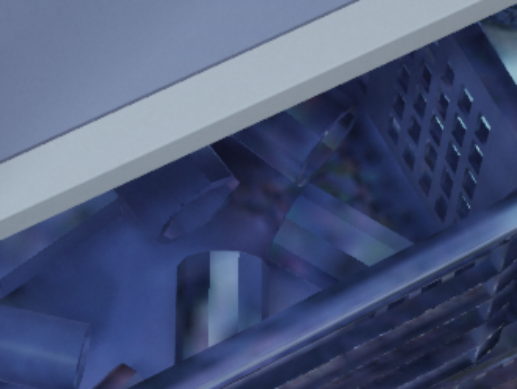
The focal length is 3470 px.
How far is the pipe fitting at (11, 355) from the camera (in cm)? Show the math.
Actual size: about 4.0 cm
Endpoints: (6, 382), (22, 309)
Apparent size = sqrt((22 - 6)^2 + (382 - 309)^2) = 75 px
Distance = focal length * actual size / apparent size = 3470 * 4.0 / 75 = 185.1 cm
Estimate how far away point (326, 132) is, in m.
1.87
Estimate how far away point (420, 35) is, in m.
1.50
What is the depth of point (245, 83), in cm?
148.5
